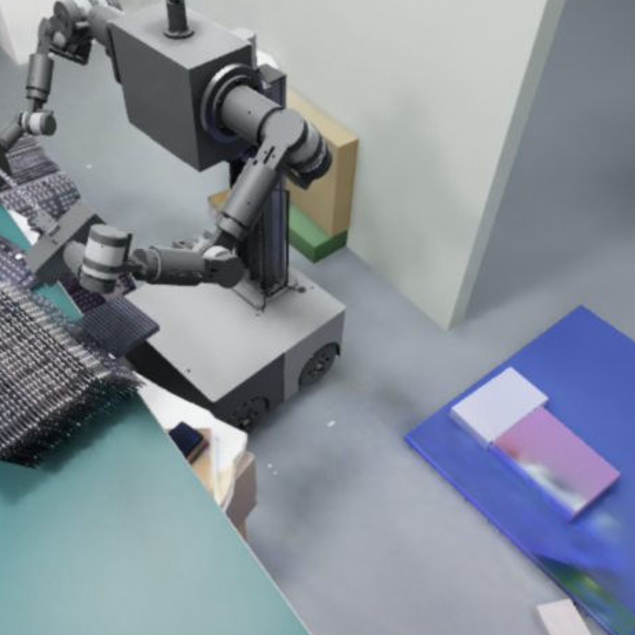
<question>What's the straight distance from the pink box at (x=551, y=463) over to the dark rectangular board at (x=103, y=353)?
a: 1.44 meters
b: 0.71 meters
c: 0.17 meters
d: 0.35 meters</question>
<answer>a</answer>
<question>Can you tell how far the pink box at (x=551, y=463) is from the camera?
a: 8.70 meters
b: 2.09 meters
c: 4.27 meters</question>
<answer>b</answer>
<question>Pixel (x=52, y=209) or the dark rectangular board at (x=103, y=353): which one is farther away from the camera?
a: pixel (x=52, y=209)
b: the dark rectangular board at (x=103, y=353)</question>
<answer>a</answer>
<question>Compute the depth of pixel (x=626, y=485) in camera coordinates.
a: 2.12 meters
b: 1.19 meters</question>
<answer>a</answer>
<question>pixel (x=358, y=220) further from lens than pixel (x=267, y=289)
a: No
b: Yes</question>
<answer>b</answer>
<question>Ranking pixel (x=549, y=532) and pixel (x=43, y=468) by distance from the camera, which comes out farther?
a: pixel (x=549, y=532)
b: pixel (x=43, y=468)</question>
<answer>a</answer>
